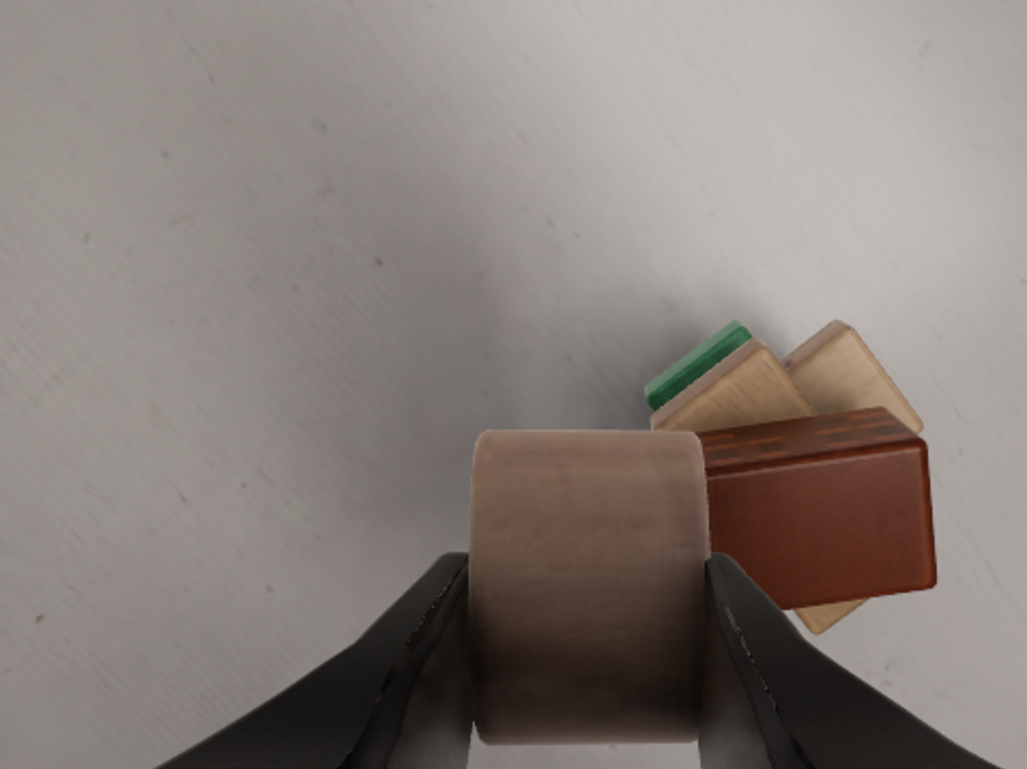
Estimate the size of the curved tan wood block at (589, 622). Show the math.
Physical span ~ 4.1 cm
Opposite edges: (589, 430), (589, 744)
Apparent span = 744 - 430 = 314 px
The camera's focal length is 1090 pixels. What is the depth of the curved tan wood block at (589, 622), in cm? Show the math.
Depth = focal length * physical span / apparent span = 1090 * 4.1 / 314 = 14.2 cm
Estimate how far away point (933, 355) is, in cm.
34.6
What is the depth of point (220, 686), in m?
0.360
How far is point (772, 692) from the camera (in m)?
0.093
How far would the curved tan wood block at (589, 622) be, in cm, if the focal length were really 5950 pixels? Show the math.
Depth = focal length * physical span / apparent span = 5950 * 4.1 / 314 = 77.7 cm
